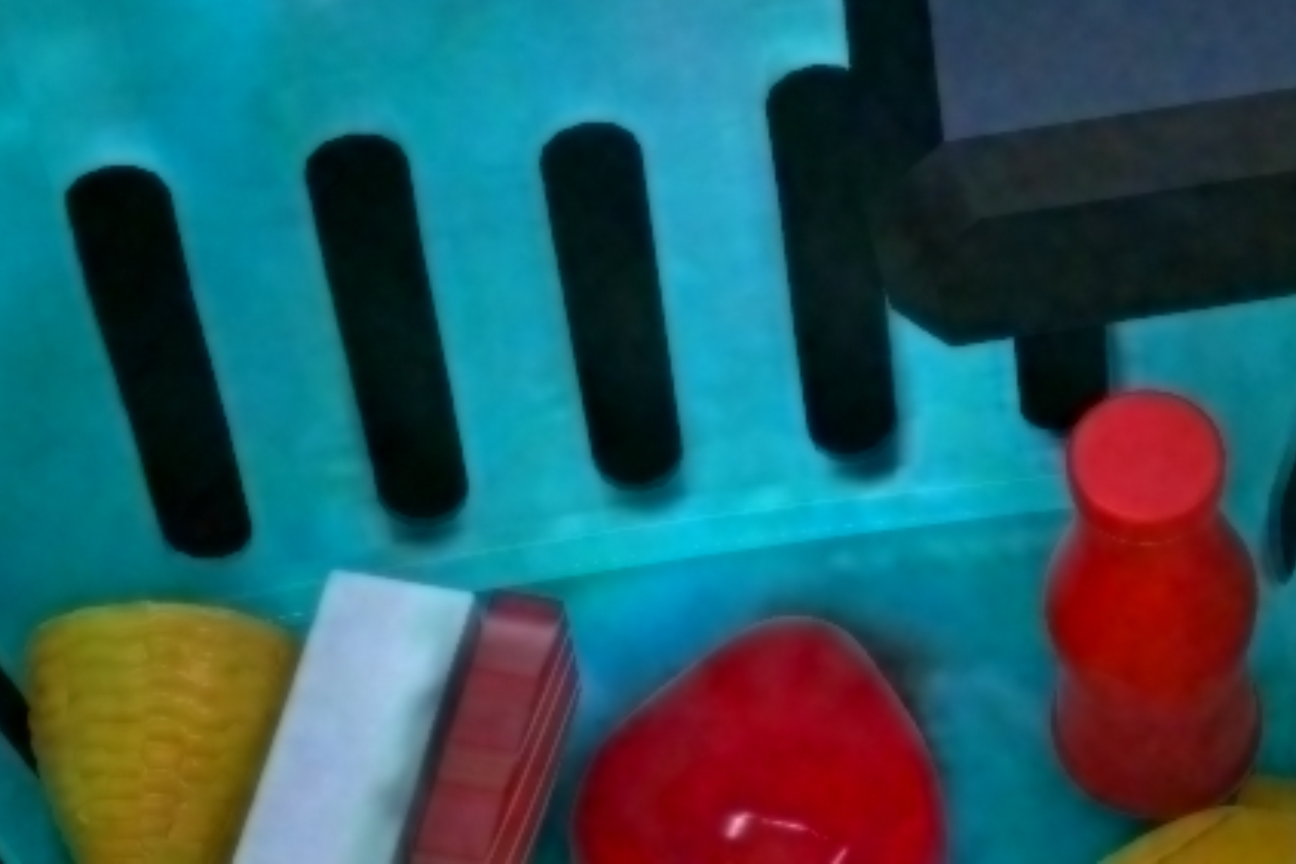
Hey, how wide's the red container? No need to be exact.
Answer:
About 3 centimetres.
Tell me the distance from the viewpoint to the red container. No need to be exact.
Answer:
About 75 centimetres.
